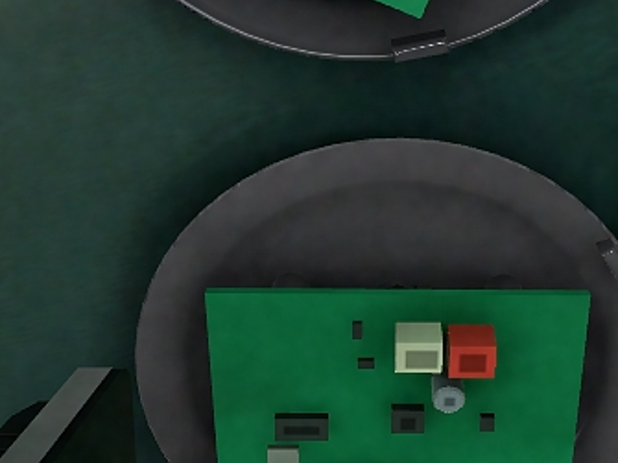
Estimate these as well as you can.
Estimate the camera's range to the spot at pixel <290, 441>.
About 6.4 inches.
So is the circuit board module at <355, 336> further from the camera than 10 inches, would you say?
No.
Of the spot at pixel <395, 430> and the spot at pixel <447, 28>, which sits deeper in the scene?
The spot at pixel <395, 430>.
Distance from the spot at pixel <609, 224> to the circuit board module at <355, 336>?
About 1.9 inches.
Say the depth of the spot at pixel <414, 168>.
About 5.8 inches.
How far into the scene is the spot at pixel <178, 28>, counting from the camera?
About 5.7 inches.
